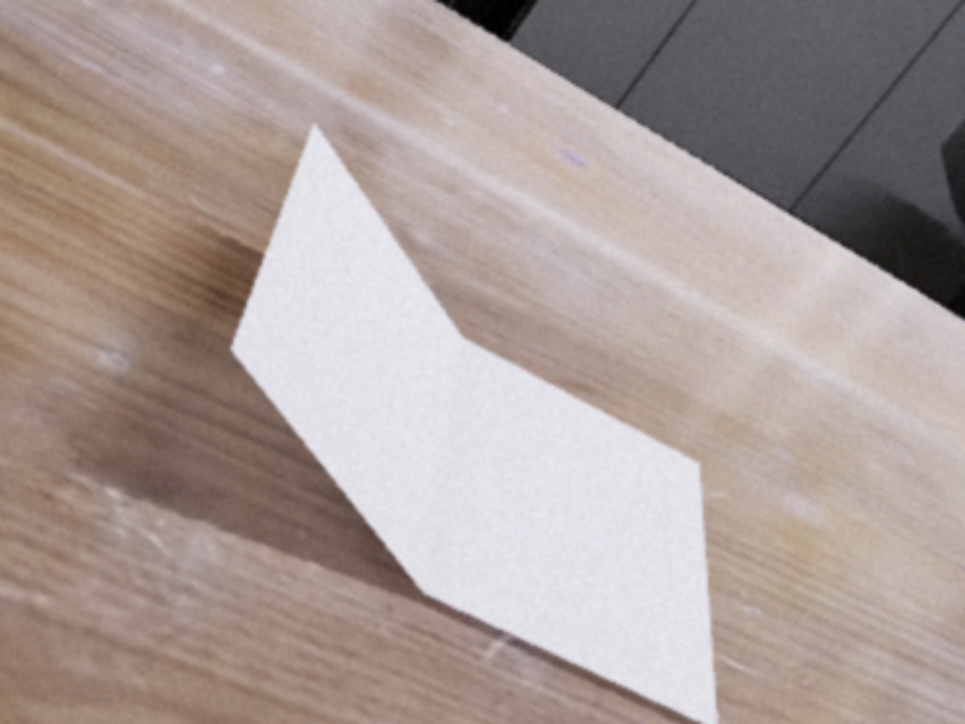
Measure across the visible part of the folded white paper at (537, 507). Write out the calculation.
Physical span: about 14.8 cm
Opposite edges: (262, 264), (712, 662)
Apparent span = sqrt((712 - 262)^2 + (662 - 264)^2) = 601 px
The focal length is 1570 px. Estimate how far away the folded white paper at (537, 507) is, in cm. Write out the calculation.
Depth = focal length * physical span / apparent span = 1570 * 14.8 / 601 = 38.7 cm
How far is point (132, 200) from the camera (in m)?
0.39
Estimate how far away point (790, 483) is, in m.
0.49
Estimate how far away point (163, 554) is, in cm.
31.3
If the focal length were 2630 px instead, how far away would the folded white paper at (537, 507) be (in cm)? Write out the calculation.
Depth = focal length * physical span / apparent span = 2630 * 14.8 / 601 = 64.8 cm
